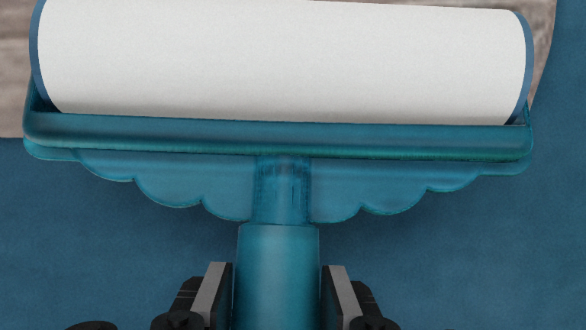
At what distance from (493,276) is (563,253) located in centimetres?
4.0

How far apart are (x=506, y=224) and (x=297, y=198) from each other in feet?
0.485

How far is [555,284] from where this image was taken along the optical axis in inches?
9.69

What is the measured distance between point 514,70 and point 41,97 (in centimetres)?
15.4

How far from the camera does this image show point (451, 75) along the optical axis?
0.151 m

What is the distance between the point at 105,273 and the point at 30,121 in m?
0.109

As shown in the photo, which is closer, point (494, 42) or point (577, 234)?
point (494, 42)

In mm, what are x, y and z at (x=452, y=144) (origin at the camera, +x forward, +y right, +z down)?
(154, 52, -7)

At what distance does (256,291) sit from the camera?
0.142 metres

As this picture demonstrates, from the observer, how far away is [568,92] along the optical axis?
0.253 meters

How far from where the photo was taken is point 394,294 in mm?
242

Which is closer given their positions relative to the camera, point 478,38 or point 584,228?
point 478,38

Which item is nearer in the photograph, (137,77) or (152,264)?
(137,77)

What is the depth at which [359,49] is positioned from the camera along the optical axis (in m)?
0.150

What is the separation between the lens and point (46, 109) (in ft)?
0.527

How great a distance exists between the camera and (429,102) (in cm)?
15.6

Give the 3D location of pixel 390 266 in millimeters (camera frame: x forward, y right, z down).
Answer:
(243, 50, 52)

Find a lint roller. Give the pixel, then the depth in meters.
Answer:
(310, 140), 0.154 meters
